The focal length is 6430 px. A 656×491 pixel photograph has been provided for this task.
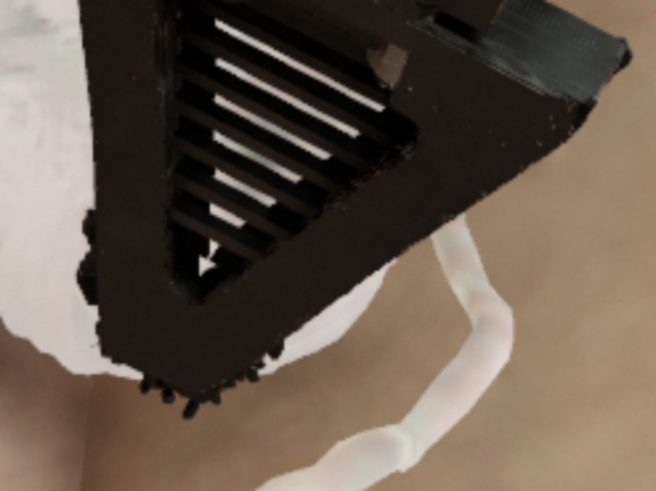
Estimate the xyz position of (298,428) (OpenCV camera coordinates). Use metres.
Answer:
(-0.004, 0.024, 0.828)

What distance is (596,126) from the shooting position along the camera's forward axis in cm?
85.4

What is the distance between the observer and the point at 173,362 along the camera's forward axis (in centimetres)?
79.3

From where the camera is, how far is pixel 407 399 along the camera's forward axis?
818 mm

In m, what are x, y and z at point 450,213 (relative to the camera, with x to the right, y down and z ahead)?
(0.014, -0.004, 0.761)

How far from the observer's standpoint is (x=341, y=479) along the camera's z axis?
2.298 feet

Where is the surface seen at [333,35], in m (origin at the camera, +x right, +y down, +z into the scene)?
(0.001, -0.025, 0.758)

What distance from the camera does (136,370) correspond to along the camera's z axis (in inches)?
31.49

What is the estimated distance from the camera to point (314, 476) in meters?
0.695

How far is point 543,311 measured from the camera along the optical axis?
81.9 cm

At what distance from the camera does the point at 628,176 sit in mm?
837

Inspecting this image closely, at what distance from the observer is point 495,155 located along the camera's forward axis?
751 millimetres
